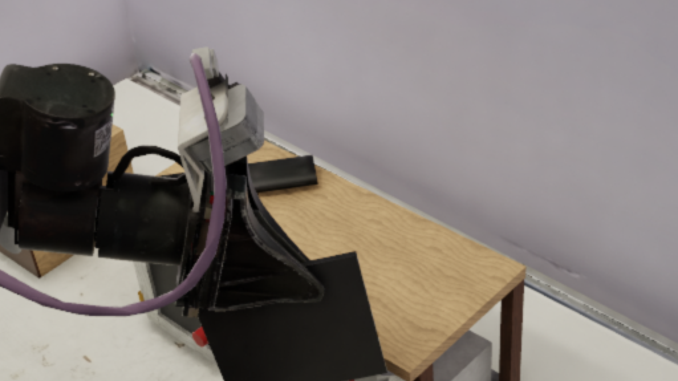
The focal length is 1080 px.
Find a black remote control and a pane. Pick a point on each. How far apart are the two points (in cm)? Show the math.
Black remote control: pixel (271, 177), depth ≈ 98.9 cm
Pane: pixel (258, 339), depth ≈ 78.1 cm
Offset across the image ≈ 12.6 cm
Depth offset = 98.9 − 78.1 = 20.8 cm
Total distance = √(offset across the image² + depth offset²) = √(12.6² + 20.8²) = 24.3 cm
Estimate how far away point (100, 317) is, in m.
1.122
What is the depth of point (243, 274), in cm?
72.5
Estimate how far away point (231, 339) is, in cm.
78.0
